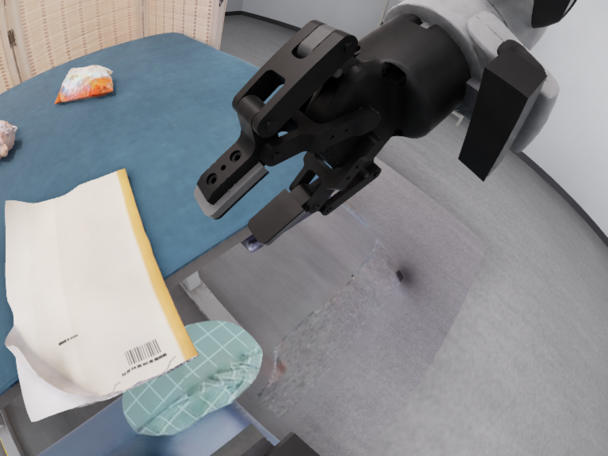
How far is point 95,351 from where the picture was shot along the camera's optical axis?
0.150m

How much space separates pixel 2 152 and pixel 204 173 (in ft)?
1.245

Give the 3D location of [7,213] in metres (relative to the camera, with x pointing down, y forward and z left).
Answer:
(-0.014, 0.165, 0.286)

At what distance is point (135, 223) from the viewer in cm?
22.1

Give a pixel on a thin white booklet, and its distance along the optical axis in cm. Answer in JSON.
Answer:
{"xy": [129, 337], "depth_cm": 16.3}

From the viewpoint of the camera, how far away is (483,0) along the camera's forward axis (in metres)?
0.112

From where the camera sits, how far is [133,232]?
0.216 m

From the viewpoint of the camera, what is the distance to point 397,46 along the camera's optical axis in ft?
0.408

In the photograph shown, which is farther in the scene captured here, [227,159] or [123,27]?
[123,27]

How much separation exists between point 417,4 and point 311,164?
12.8 centimetres

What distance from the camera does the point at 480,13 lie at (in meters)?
0.111

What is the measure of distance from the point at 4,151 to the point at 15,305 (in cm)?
25.4

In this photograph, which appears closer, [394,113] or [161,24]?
[394,113]

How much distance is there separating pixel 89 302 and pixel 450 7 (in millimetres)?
318

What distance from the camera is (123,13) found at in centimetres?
61.0

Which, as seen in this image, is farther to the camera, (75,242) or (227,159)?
(75,242)

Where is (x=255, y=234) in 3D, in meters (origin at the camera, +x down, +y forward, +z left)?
(0.005, 0.192, 0.033)

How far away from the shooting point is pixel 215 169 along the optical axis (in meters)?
0.131
